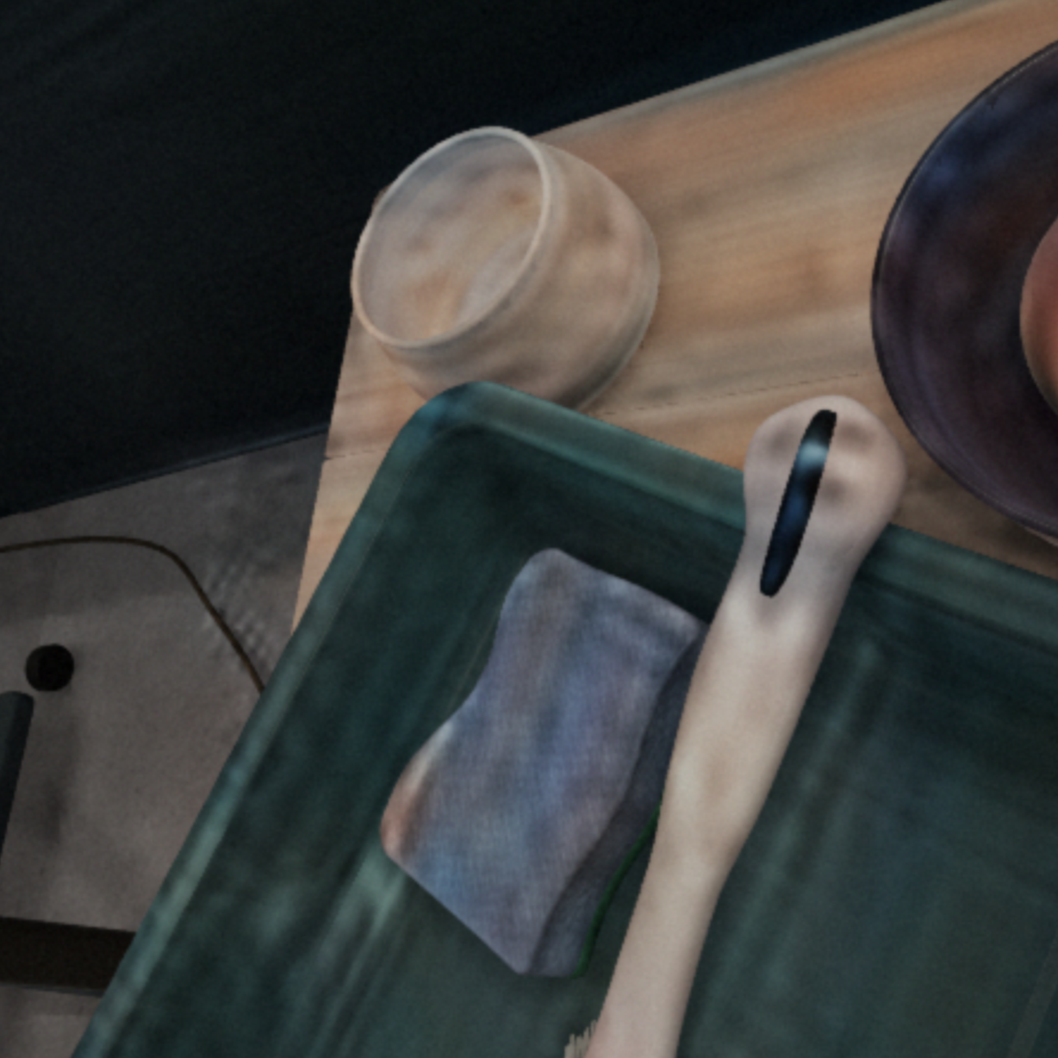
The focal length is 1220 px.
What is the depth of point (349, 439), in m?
0.542
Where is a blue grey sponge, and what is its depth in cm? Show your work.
Location: (584, 675)
Edge pixels: (467, 926), (636, 583)
Size in pixels = √((636 - 467)² + (926 - 583)²) = 382 px
True size ≈ 11.4 cm
Distance from the camera = focal length × true size / size in pixels = 1220 × 11.4 / 382 = 36.4 cm
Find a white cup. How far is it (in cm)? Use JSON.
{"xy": [546, 239], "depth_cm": 42.8}
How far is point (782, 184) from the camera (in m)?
0.453
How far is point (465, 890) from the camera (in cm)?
37.0
